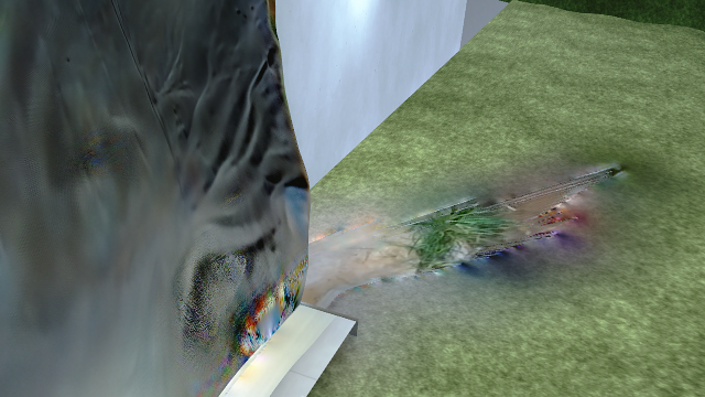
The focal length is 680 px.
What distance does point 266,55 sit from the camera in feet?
7.158

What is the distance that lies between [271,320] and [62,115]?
103.3cm

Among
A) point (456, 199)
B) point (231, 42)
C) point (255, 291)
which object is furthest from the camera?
point (456, 199)

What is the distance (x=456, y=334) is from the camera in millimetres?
2462

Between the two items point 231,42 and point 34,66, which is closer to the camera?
point 34,66

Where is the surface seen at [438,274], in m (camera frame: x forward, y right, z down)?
(2.800, 0.357, 0.311)

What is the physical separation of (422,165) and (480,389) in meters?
1.704

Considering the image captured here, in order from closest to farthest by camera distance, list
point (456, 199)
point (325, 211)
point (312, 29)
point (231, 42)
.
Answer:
point (231, 42), point (312, 29), point (325, 211), point (456, 199)

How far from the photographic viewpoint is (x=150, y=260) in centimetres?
178.3

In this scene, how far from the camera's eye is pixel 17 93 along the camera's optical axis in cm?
139.7

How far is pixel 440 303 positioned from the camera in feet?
8.595

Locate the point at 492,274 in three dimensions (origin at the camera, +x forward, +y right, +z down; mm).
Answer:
(2829, 585, 314)

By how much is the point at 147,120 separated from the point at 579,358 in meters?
1.663

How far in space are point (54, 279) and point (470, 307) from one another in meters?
1.615

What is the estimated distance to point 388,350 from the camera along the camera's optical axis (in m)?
2.361

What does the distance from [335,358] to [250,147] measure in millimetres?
768

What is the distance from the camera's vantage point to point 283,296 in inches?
92.48

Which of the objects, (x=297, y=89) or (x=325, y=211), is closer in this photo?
(x=297, y=89)

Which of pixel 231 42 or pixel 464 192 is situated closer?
pixel 231 42

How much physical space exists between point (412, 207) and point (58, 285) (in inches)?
80.80

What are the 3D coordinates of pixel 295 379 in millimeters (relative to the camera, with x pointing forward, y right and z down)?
(2083, -174, 556)

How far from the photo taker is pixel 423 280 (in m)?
2.750

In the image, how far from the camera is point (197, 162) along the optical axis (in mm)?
1958
